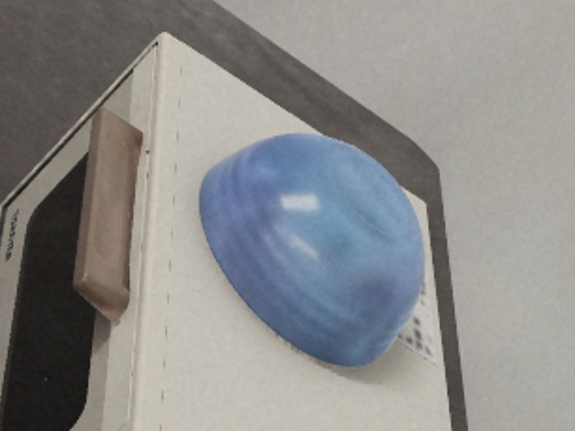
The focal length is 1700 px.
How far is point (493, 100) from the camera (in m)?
1.541
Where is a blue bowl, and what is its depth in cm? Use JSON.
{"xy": [282, 251], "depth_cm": 83.7}
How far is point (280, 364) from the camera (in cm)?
83.6
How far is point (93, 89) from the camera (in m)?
1.265
